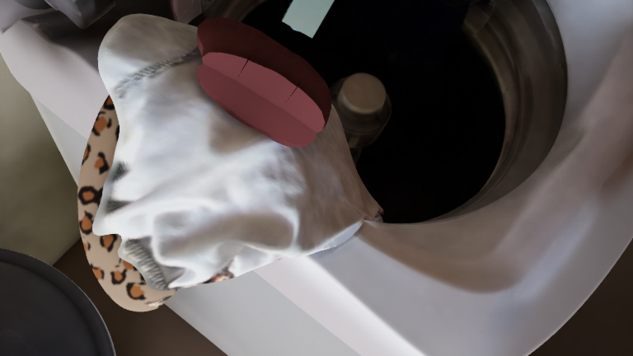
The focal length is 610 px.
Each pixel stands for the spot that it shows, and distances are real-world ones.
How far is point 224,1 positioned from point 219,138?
1.440ft

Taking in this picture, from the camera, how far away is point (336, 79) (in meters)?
1.330

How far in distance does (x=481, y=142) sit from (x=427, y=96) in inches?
6.93

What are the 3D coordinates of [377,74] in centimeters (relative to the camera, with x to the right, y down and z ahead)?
(13.0, -21.9, 128.4)

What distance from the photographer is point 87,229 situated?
1.573 ft

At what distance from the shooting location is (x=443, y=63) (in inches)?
44.95

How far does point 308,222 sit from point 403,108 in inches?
33.57

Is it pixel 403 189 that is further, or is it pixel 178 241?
pixel 403 189

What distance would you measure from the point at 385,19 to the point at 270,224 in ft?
1.970

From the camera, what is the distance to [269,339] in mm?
958

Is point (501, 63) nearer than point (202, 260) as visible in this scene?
No

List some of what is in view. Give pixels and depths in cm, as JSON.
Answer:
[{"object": "white garment", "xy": [173, 225], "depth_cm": 46.6}]

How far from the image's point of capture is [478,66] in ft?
3.508

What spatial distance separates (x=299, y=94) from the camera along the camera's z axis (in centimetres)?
47.7

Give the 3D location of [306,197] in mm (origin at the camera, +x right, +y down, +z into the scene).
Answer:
(-9, 16, 512)

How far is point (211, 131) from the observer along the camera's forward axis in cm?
47.1

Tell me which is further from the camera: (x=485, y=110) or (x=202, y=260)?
(x=485, y=110)

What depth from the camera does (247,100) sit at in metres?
0.477
